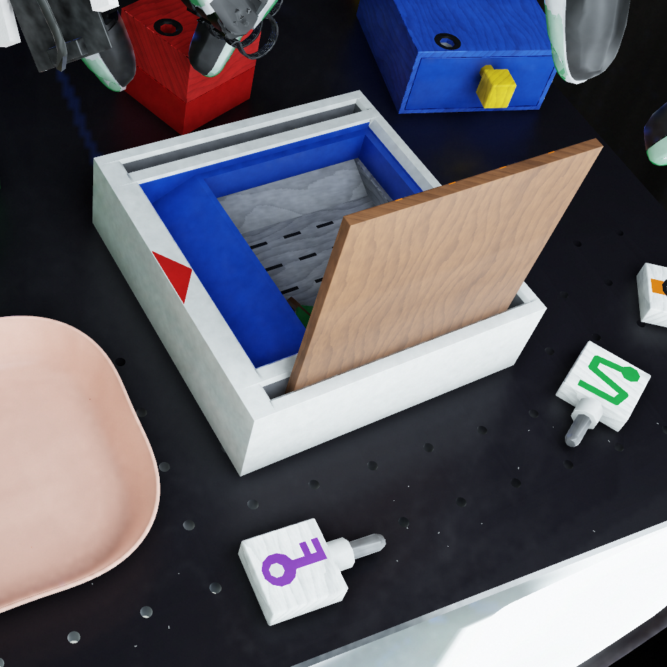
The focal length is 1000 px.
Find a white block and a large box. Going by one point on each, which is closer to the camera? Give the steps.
White block: at (611, 392), depth ~ 48.4 cm
Large box: at (244, 386), depth ~ 41.7 cm
Depths: 41.7 < 48.4
Closer: large box
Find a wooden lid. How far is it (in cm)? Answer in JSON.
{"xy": [475, 272], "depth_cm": 41.4}
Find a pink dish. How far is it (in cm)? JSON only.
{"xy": [17, 417], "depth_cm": 44.5}
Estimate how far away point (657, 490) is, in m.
0.467
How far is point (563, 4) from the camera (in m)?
0.345
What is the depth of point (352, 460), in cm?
45.6
